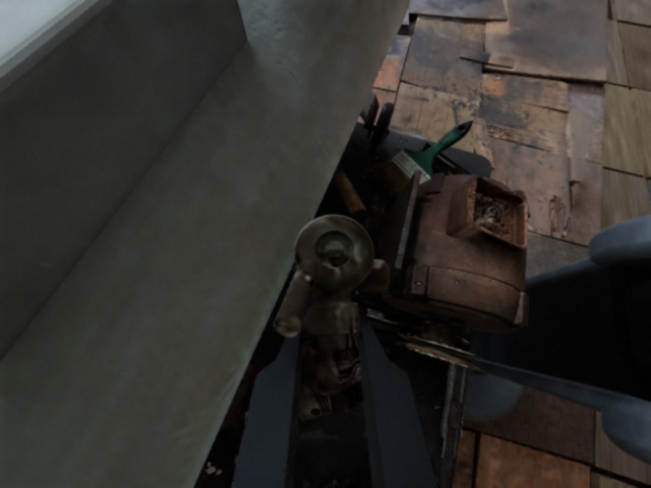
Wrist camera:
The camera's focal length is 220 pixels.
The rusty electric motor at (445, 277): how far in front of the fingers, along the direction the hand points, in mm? 114 mm
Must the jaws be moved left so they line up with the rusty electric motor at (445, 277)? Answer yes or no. No
